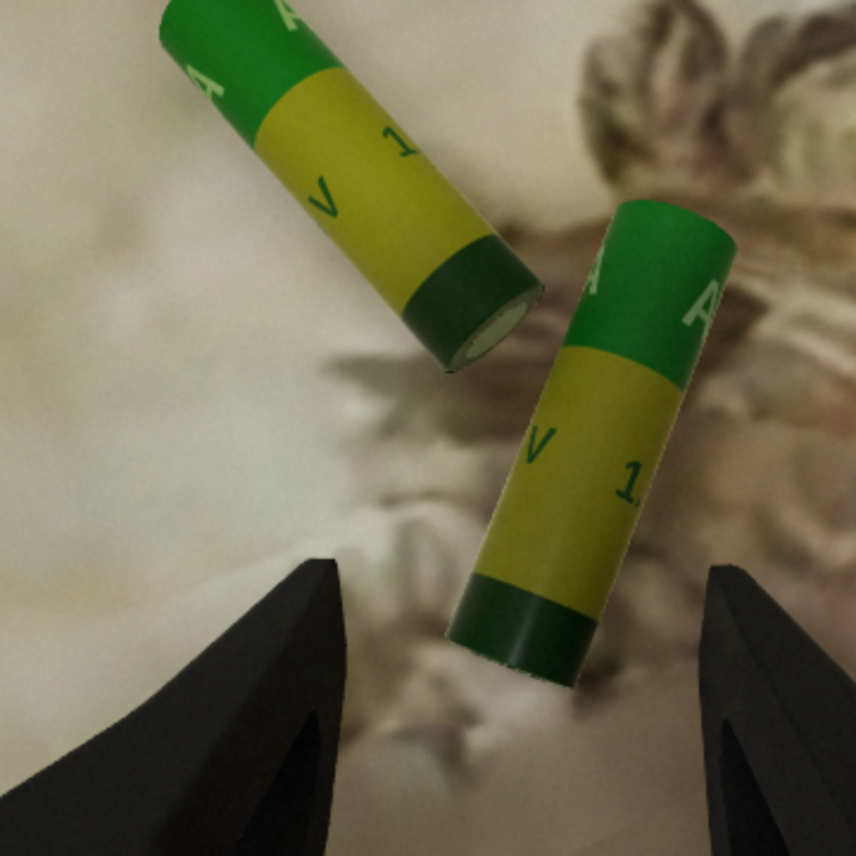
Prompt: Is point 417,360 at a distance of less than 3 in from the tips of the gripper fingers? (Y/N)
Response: Y

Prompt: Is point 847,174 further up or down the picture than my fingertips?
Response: up

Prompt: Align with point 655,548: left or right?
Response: right

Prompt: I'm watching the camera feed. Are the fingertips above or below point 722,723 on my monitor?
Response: above

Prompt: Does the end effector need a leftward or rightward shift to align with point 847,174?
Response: right

